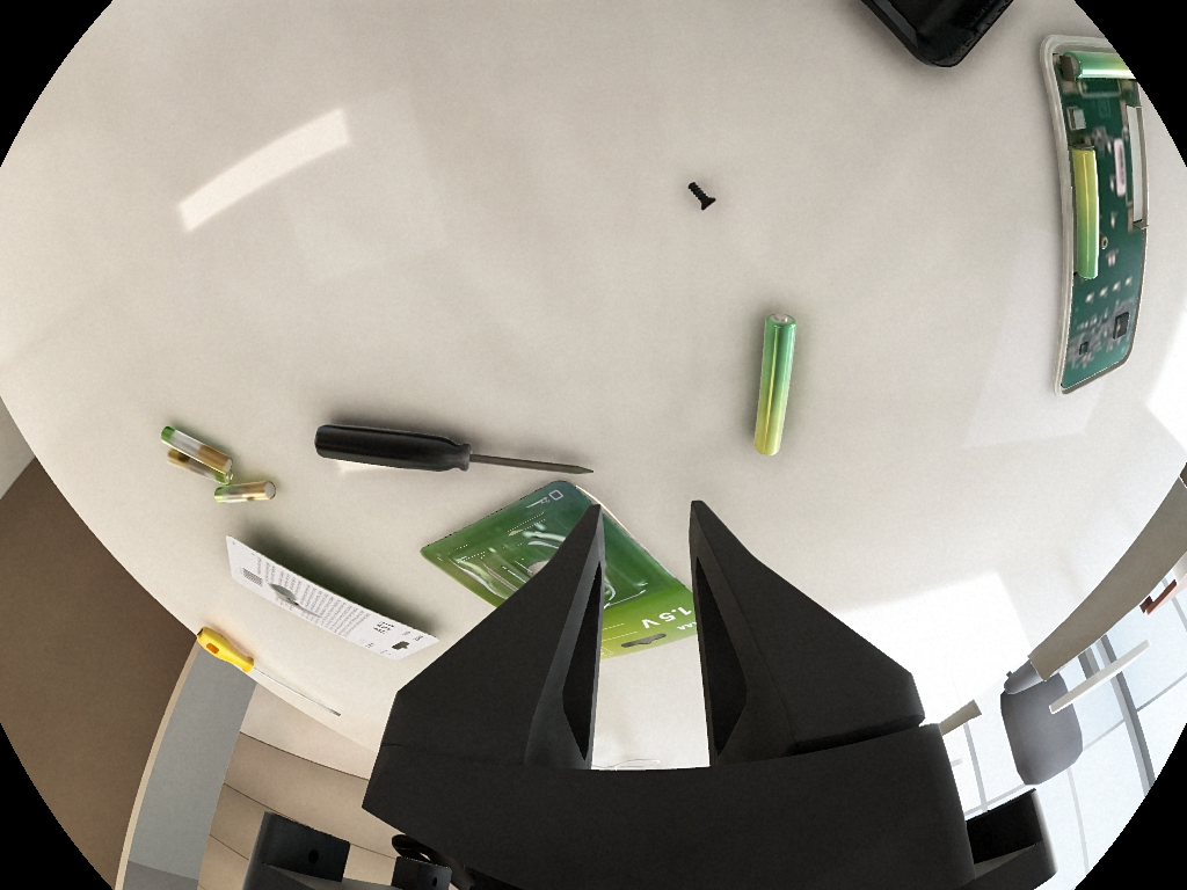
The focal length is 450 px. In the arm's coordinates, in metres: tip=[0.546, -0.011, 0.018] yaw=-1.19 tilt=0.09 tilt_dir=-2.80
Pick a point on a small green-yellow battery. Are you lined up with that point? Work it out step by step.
Small green-yellow battery: pixel (771, 384)
Spot straight below the gripper: (643, 462)
Error right in the picture ≈ 0.033 m
Error up in the picture ≈ 0.032 m
Picture right, in the arm's axes = (cos(yaw), sin(yaw)) = (cos(-1.19), sin(-1.19)) = (0.372, -0.928)
Picture up, in the arm's axes = (-sin(yaw), cos(yaw)) = (0.928, 0.372)
Move = error right · picture right + error up · picture up = 0.033 · (0.372, -0.928) + 0.032 · (0.928, 0.372) = (0.042, -0.019) m
Goal = tip + move = (0.546, -0.011) + (0.042, -0.019) = (0.588, -0.030) m
Length of the move = √(0.042² + (-0.019)²) = 0.046 m
Lined up (within 0.02 m)? 0.046 ≥ 0.02, so no
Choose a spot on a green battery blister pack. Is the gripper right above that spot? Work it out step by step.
Green battery blister pack: pixel (619, 621)
Spot straight below the gripper: (643, 462)
Error right in the picture ≈ -0.012 m
Error up in the picture ≈ -0.097 m
Picture right, in the arm's axes = (cos(yaw), sin(yaw)) = (cos(-1.19), sin(-1.19)) = (0.372, -0.928)
Picture up, in the arm's axes = (-sin(yaw), cos(yaw)) = (0.928, 0.372)
Move = error right · picture right + error up · picture up = -0.012 · (0.372, -0.928) + (-0.097) · (0.928, 0.372) = (-0.094, -0.025) m
Goal = tip + move = (0.546, -0.011) + (-0.094, -0.025) = (0.452, -0.036) m
Length of the move = √((-0.094)² + (-0.025)²) = 0.097 m
Lined up (within 0.02 m)? 0.097 ≥ 0.02, so no
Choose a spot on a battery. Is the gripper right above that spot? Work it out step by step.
Battery: pixel (221, 495)
Spot straight below the gripper: (643, 462)
Error right in the picture ≈ -0.183 m
Error up in the picture ≈ -0.007 m
Picture right, in the arm's axes = (cos(yaw), sin(yaw)) = (cos(-1.19), sin(-1.19)) = (0.372, -0.928)
Picture up, in the arm's axes = (-sin(yaw), cos(yaw)) = (0.928, 0.372)
Move = error right · picture right + error up · picture up = -0.183 · (0.372, -0.928) + (-0.007) · (0.928, 0.372) = (-0.075, 0.167) m
Goal = tip + move = (0.546, -0.011) + (-0.075, 0.167) = (0.471, 0.156) m
Length of the move = √((-0.075)² + 0.167²) = 0.183 m
Lined up (within 0.02 m)? 0.183 ≥ 0.02, so no
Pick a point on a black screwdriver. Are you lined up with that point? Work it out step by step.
Black screwdriver: pixel (349, 439)
Spot straight below the gripper: (643, 462)
Error right in the picture ≈ -0.089 m
Error up in the picture ≈ 0.020 m
Picture right, in the arm's axes = (cos(yaw), sin(yaw)) = (cos(-1.19), sin(-1.19)) = (0.372, -0.928)
Picture up, in the arm's axes = (-sin(yaw), cos(yaw)) = (0.928, 0.372)
Move = error right · picture right + error up · picture up = -0.089 · (0.372, -0.928) + 0.020 · (0.928, 0.372) = (-0.015, 0.090) m
Goal = tip + move = (0.546, -0.011) + (-0.015, 0.090) = (0.531, 0.079) m
Length of the move = √((-0.015)² + 0.090²) = 0.091 m
Lined up (within 0.02 m)? 0.091 ≥ 0.02, so no
